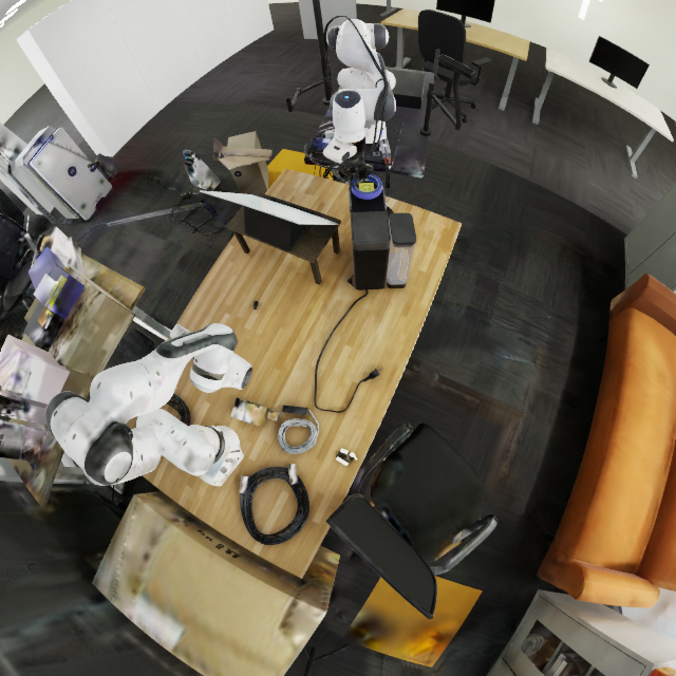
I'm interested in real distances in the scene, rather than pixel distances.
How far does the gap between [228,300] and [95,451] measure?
939 millimetres

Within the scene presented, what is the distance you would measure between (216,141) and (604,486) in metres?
3.180

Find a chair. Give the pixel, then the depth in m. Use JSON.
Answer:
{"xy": [449, 502], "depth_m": 1.228}

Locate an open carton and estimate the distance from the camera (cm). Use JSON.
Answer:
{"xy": [241, 163], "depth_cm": 200.8}

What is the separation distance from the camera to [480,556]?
151.0cm

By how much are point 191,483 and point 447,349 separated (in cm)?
154.1

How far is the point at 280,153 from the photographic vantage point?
8.554 ft

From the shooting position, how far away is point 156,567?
0.876 m

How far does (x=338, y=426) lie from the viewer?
1.116m

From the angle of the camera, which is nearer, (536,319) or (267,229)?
(267,229)

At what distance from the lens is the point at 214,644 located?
0.771 meters

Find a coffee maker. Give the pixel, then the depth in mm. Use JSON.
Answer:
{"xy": [375, 250], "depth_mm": 1023}

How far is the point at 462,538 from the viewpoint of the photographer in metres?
1.152

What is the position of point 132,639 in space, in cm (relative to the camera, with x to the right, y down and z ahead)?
(-82.4, 120.9, 76.8)

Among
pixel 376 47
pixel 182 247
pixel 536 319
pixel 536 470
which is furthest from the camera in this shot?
pixel 182 247

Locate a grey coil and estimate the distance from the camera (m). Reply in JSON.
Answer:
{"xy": [284, 447], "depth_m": 1.084}

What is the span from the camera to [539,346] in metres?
1.887

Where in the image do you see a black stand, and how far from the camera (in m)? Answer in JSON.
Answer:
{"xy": [311, 249], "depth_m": 1.125}

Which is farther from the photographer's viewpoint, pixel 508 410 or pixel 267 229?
pixel 508 410

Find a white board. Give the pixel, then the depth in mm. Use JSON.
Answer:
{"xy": [284, 221], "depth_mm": 1047}

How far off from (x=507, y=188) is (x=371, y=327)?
2064mm

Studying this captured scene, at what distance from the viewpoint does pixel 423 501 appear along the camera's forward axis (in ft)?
4.067

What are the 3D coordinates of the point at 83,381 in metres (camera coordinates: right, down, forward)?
(-1.150, 0.198, 1.208)
